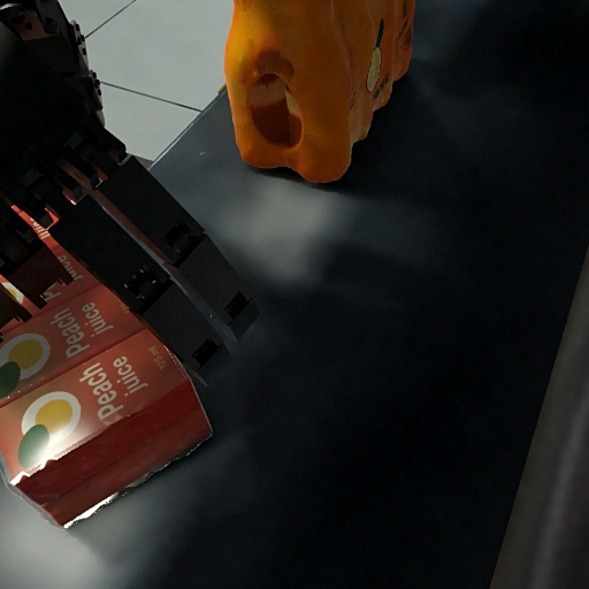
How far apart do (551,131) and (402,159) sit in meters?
0.15

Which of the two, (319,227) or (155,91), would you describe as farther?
(155,91)

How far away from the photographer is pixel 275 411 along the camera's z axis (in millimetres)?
406

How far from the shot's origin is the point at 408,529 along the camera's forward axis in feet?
1.16

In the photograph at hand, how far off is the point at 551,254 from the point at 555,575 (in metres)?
0.26

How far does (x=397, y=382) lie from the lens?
413 millimetres

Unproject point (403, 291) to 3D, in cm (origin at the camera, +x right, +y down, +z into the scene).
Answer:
(8.3, -0.2, 45.9)

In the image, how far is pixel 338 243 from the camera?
1.619 ft

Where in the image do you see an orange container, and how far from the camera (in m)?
(320, 62), 0.441 m

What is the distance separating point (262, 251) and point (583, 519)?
0.993 feet

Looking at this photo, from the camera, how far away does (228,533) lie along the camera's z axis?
361 millimetres

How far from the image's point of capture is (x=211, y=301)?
347 mm

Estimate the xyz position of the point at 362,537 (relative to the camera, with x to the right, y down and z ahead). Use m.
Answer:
(0.040, 0.140, 0.353)

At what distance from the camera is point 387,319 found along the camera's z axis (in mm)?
445

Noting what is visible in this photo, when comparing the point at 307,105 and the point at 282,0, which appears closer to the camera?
the point at 282,0

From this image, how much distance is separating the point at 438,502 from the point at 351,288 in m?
0.17

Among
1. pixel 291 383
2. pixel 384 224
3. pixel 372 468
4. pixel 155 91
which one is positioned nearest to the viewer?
pixel 372 468

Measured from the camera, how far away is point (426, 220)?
0.50 m
